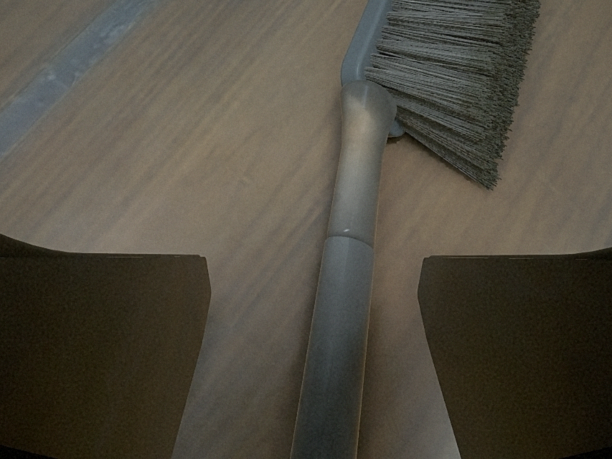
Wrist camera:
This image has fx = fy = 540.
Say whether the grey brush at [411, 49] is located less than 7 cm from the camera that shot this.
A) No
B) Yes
A
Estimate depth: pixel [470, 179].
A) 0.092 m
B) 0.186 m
B
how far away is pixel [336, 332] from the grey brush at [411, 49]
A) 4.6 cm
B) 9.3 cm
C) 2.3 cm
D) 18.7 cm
B
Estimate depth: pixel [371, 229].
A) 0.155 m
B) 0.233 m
A
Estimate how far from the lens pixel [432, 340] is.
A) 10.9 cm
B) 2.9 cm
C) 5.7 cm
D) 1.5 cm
A
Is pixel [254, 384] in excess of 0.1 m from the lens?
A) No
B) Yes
B
